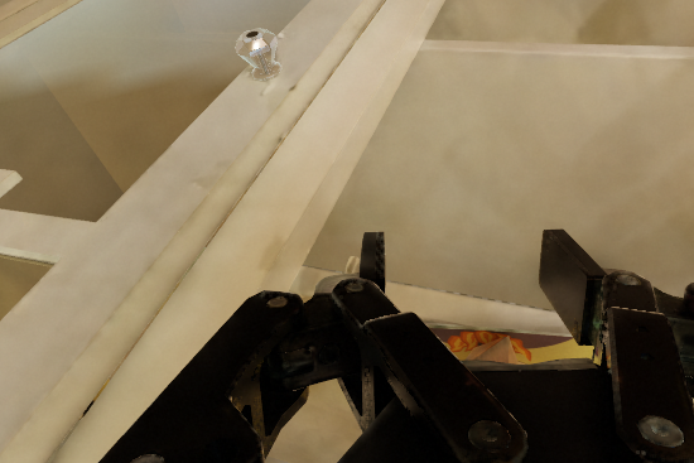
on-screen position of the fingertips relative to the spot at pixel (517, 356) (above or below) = above
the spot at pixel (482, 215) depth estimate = 0.601 m
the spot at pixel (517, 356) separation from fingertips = 0.104 m
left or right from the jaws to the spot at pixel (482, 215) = right
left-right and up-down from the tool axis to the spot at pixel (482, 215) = right 0.095 m, down 0.131 m
